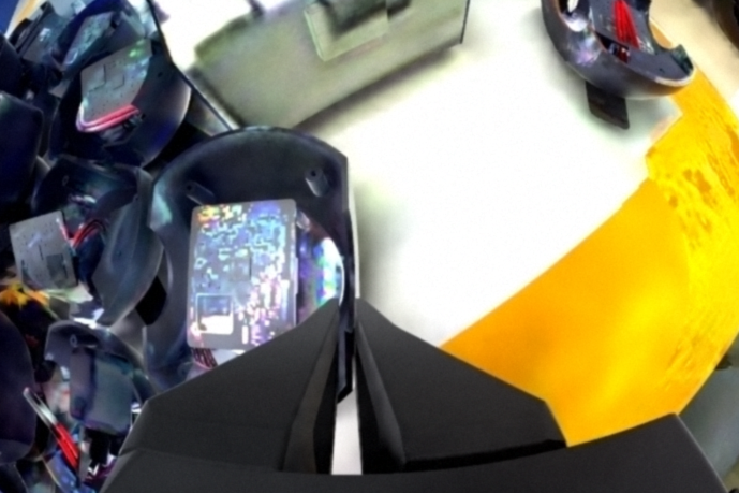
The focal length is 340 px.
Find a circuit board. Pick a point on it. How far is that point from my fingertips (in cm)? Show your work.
Where the fingertips would meet: pixel (346, 315), depth: about 10.8 cm
Circuit board: pixel (225, 295), depth: about 11.1 cm
Ahead = object depth - fingertip depth = 11.1 - 10.8 = 0.3 cm
Right of the fingertips: about -4.1 cm
Down from the fingertips: about -0.6 cm
Total distance = sqrt(ahead^2 + right^2 + down^2) = sqrt(0.3^2 + (-4.1)^2 + (-0.6)^2) = 4.2 cm
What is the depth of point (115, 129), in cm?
17.1
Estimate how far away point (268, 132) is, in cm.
11.2
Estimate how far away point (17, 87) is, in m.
0.16
